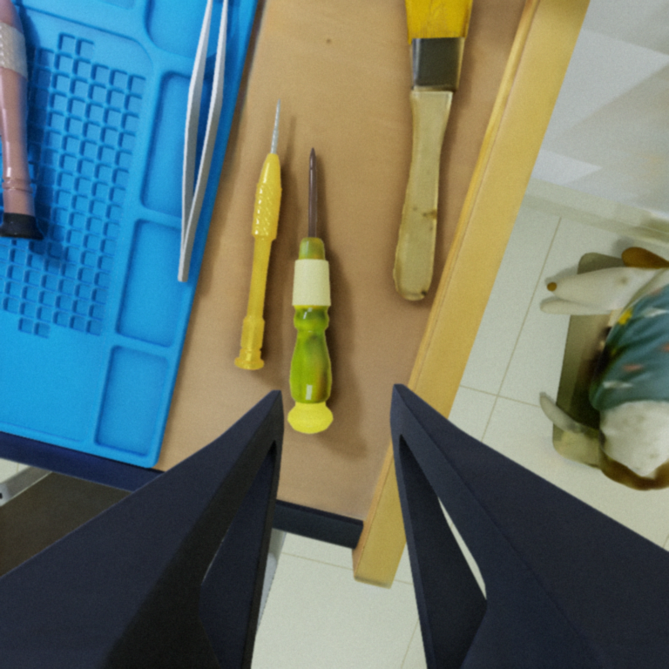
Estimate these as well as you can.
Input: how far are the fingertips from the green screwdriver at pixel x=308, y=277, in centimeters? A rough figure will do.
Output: roughly 6 centimetres
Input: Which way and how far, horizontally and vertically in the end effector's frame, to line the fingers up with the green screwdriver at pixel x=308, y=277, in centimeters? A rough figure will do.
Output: left 1 centimetre, then up 2 centimetres
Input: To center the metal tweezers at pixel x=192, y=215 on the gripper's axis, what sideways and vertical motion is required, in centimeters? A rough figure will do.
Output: left 6 centimetres and up 4 centimetres
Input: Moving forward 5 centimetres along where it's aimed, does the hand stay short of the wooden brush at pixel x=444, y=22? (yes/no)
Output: yes
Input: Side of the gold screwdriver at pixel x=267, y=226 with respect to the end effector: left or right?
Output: left
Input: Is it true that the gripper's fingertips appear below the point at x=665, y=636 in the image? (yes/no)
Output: no
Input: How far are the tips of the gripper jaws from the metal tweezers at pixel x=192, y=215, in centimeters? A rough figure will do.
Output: roughly 10 centimetres
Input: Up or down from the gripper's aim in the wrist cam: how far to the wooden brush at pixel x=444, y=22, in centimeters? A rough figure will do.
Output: up 11 centimetres
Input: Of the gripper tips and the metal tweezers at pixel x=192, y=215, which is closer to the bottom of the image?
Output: the gripper tips
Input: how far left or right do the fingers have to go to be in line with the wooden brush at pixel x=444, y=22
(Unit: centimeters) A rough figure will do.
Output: right 4 centimetres
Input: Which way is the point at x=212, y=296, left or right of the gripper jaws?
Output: left
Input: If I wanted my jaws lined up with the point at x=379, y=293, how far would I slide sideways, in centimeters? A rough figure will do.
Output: right 2 centimetres
